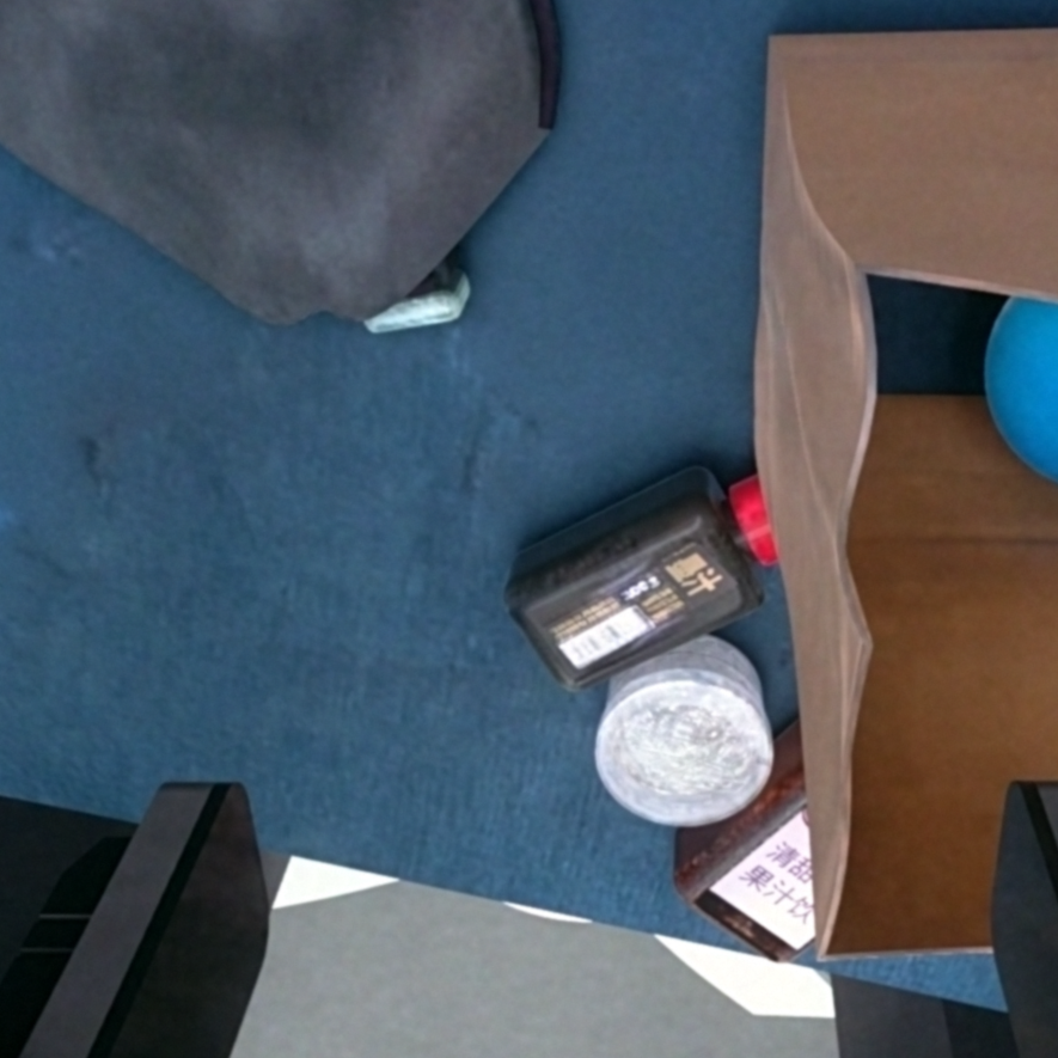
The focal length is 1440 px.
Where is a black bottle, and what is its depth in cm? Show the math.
Pixel: (610, 569)
Edges: (524, 637), (741, 529)
Span in pixels = √((741 - 524)² + (637 - 529)²) = 242 px
True span ≈ 7.5 cm
Depth = focal length × true span / span in pixels = 1440 × 7.5 / 242 = 44.6 cm
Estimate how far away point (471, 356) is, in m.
0.436
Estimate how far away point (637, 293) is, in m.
0.426
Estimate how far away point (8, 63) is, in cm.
37.7
